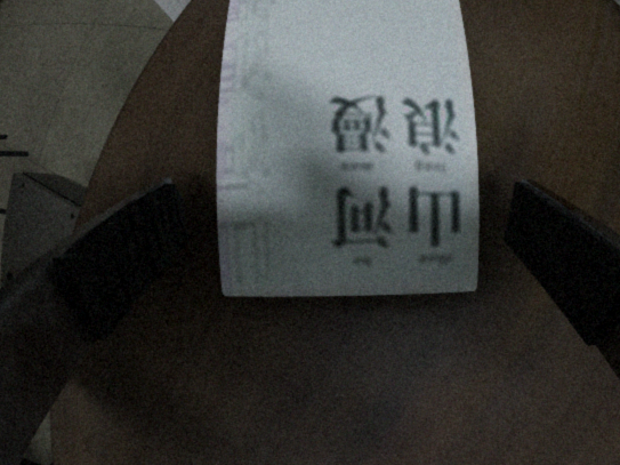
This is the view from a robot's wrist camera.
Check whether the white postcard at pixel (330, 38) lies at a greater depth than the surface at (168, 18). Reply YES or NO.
NO
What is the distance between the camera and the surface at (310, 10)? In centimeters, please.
10.4 centimeters
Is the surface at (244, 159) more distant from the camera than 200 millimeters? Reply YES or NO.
NO
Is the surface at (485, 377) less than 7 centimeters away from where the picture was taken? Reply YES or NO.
NO
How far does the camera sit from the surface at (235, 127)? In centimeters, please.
10.9 centimeters
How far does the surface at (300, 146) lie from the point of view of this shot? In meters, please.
0.107 meters
